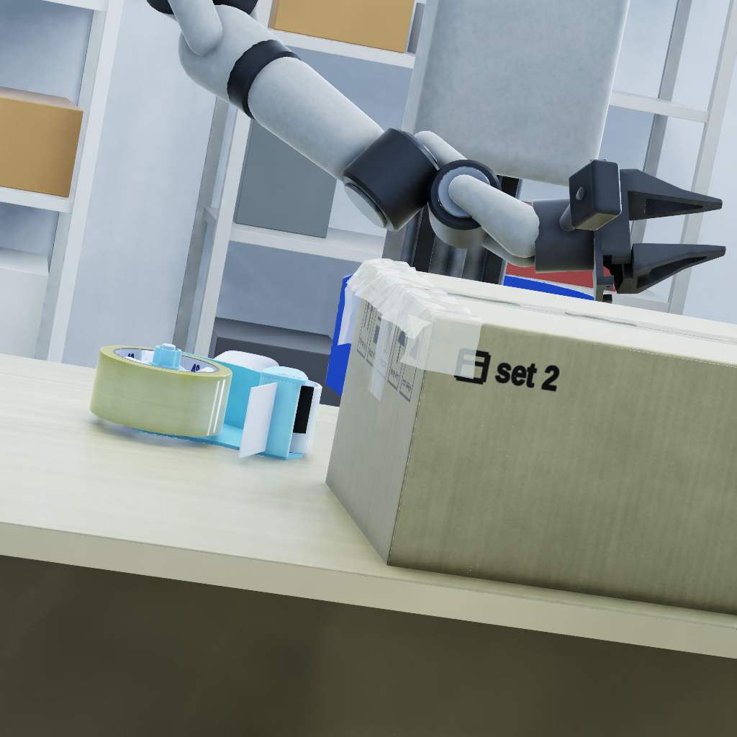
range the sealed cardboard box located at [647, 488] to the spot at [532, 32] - 73 cm.
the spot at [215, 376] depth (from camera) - 185 cm.
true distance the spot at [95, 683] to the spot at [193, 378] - 27 cm.
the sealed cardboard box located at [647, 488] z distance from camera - 161 cm.
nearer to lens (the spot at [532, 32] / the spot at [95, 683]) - The spot at [95, 683].
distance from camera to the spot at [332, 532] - 166 cm.
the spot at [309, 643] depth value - 169 cm.
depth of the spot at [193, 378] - 184 cm.
